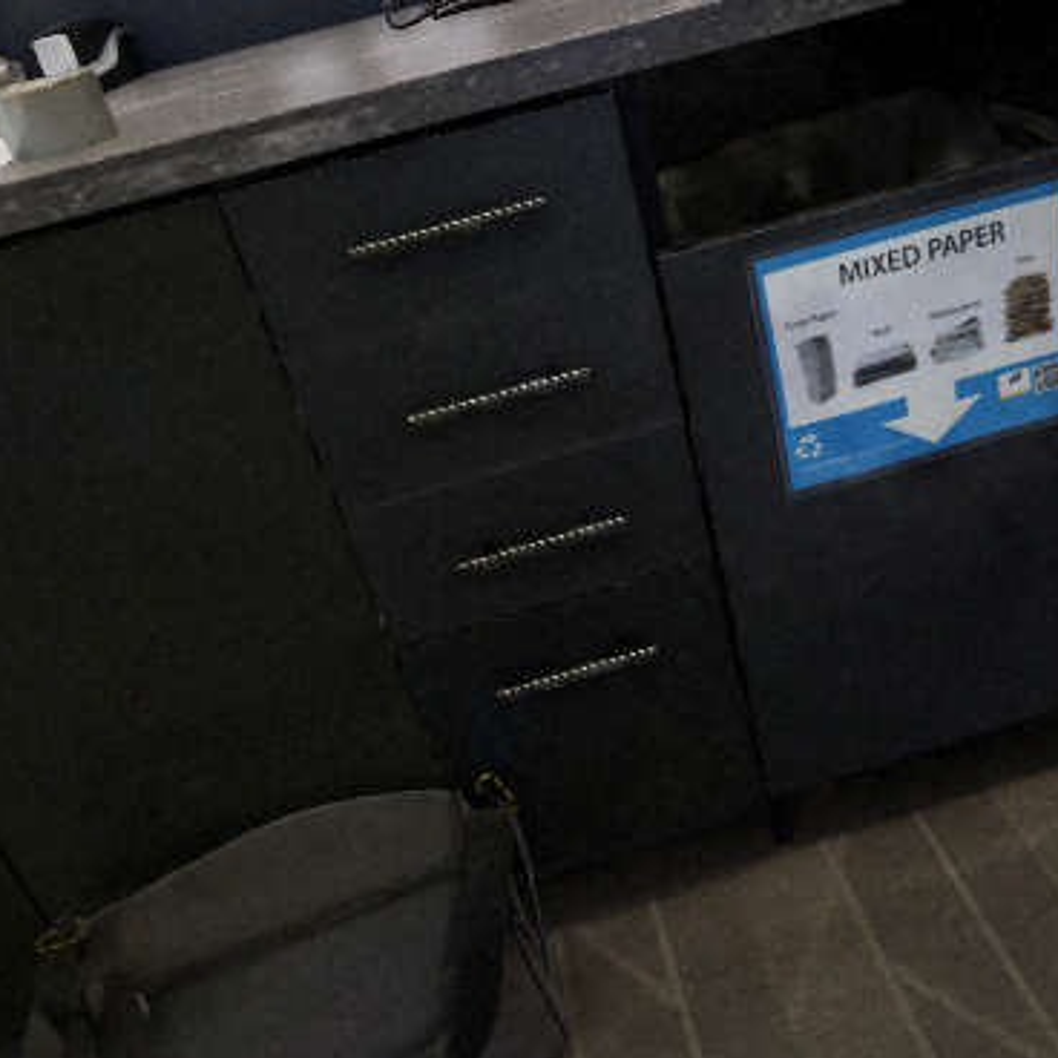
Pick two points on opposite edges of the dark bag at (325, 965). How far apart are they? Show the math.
Physical span ~ 46.1 cm
Endpoints: (29, 1022), (540, 924)
Apparent span = sqrt((540 - 29)**2 + (1022 - 924)**2) = 520 px
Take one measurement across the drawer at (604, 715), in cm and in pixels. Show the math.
Physical span ~ 30.3 cm
Endpoints: (440, 764), (738, 677)
Apparent span = sqrt((738 - 440)**2 + (764 - 677)**2) = 310 px
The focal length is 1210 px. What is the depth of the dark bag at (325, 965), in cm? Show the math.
Distance from the camera = focal length * physical span / apparent span = 1210 * 46.1 / 520 = 107.3 cm
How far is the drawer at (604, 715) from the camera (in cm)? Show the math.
Distance from the camera = focal length * physical span / apparent span = 1210 * 30.3 / 310 = 118.3 cm
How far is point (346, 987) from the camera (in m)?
1.07
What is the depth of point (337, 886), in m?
1.08
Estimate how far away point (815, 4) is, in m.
0.90
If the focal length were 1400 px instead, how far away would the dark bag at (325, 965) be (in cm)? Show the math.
Distance from the camera = focal length * physical span / apparent span = 1400 * 46.1 / 520 = 124.1 cm
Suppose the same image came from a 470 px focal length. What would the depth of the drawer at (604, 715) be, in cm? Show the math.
Distance from the camera = focal length * physical span / apparent span = 470 * 30.3 / 310 = 45.9 cm
